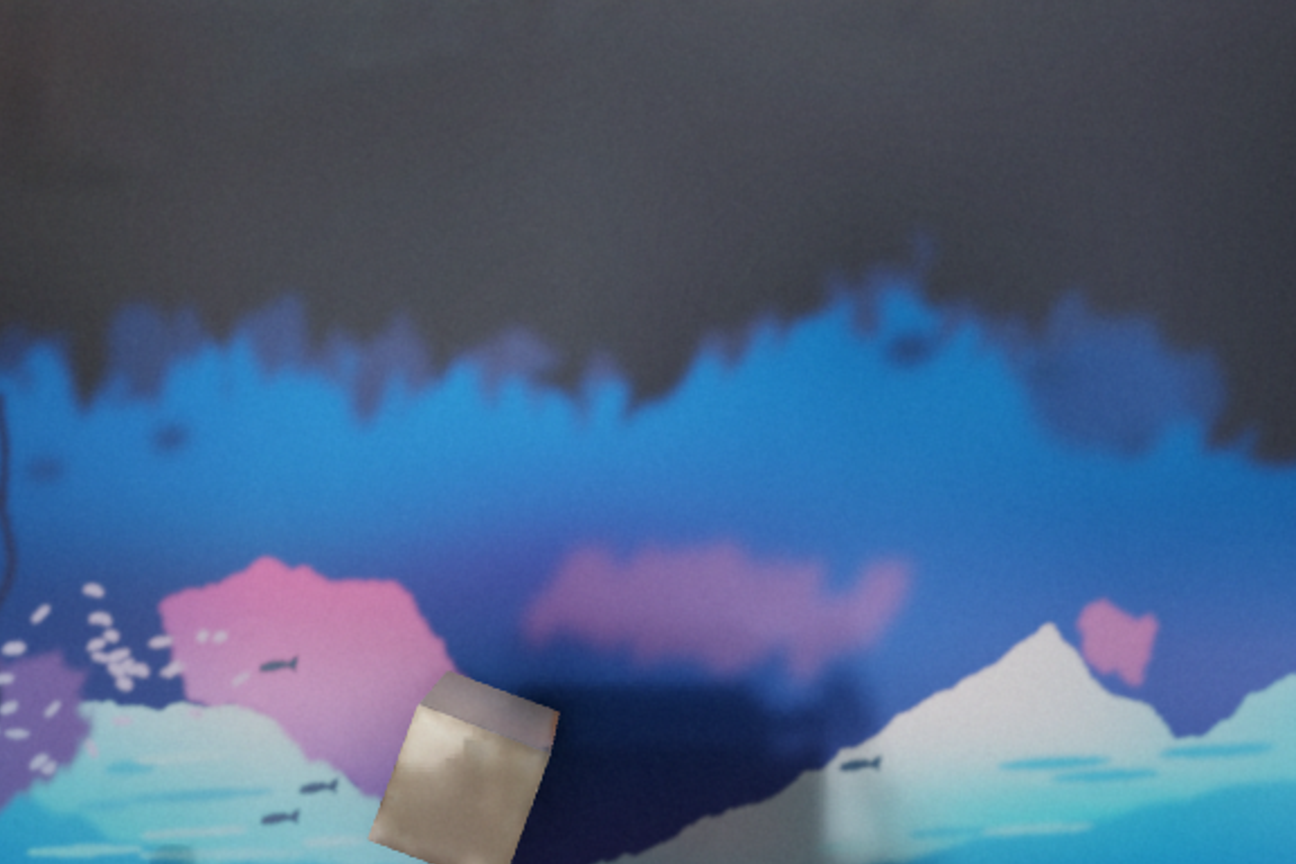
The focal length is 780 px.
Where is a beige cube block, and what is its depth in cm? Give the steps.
Pixel: (430, 808)
Opposite edges: (400, 752), (532, 801)
Size in the image = √((532 - 400)² + (801 - 752)²) = 141 px
Actual size ≈ 5.0 cm
Distance = focal length · actual size / size in the image = 780 · 5.0 / 141 = 27.7 cm
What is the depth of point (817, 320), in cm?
33.8
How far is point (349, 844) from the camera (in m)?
0.323
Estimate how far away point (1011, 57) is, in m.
0.346
